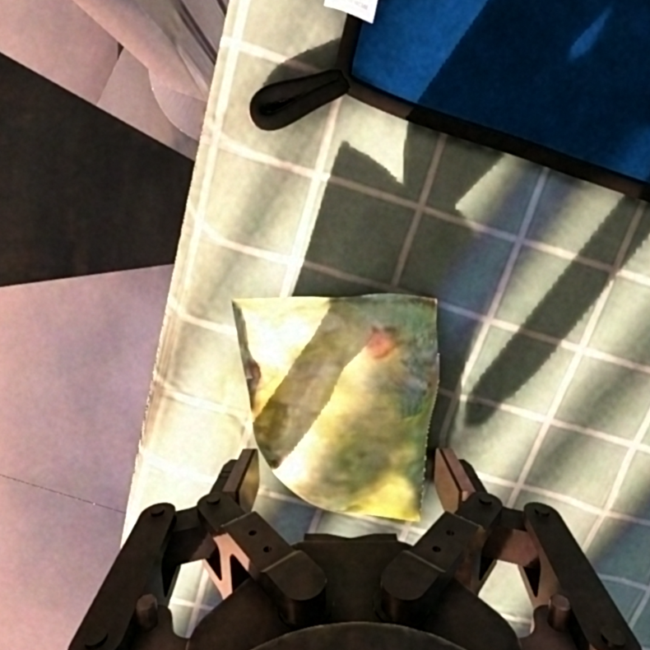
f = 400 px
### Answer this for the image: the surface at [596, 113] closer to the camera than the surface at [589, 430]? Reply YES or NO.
YES

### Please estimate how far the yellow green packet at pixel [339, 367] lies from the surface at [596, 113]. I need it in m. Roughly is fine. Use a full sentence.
The segment joining the yellow green packet at pixel [339, 367] and the surface at [596, 113] has a length of 0.15m.

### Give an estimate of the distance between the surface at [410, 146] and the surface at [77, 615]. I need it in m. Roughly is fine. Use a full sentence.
The surface at [410, 146] and the surface at [77, 615] sit about 1.38m from each other.

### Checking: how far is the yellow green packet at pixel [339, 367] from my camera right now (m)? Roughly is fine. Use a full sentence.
The distance from the camera to the yellow green packet at pixel [339, 367] comes out to 0.17m.

